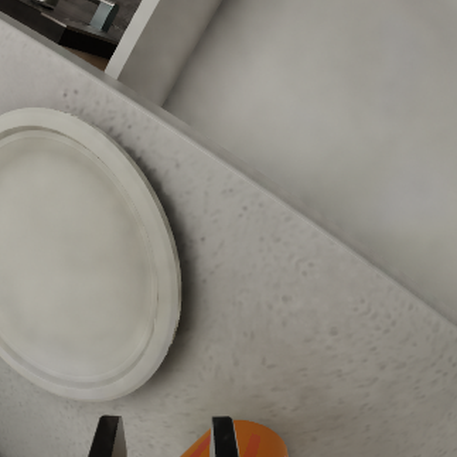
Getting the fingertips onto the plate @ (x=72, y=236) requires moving 6 cm left, 4 cm up and 11 cm forward.
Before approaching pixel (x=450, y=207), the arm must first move 23 cm right and 4 cm up.
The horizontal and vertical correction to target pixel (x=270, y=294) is 5 cm right and 2 cm up.
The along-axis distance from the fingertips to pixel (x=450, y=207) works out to 17 cm.
